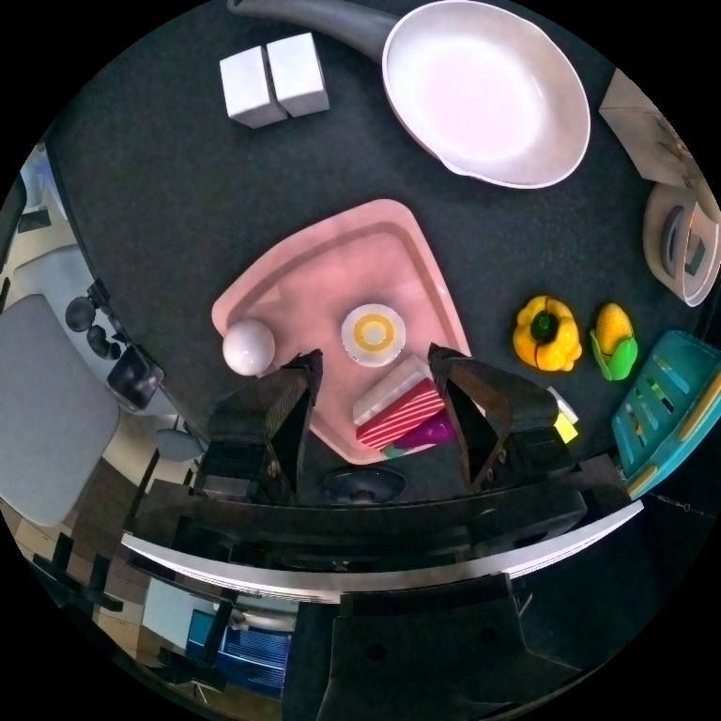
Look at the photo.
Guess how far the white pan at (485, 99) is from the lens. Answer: 4 inches
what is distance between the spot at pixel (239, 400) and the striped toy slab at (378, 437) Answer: 6 inches
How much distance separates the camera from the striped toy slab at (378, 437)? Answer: 8 inches
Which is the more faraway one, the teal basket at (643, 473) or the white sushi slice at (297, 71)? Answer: the teal basket
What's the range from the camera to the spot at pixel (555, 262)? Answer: 6 inches
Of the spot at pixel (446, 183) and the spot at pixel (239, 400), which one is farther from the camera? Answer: the spot at pixel (446, 183)
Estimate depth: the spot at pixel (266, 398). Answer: 3 inches
